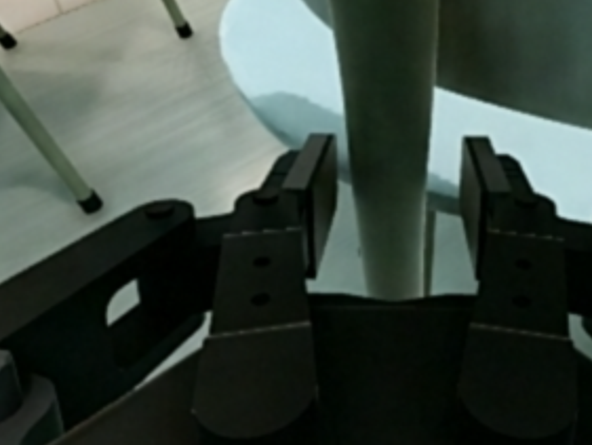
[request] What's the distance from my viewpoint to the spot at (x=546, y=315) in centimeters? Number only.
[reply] 7.2
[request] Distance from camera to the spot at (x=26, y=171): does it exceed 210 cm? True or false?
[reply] false
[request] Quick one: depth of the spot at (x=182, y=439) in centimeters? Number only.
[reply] 7.1
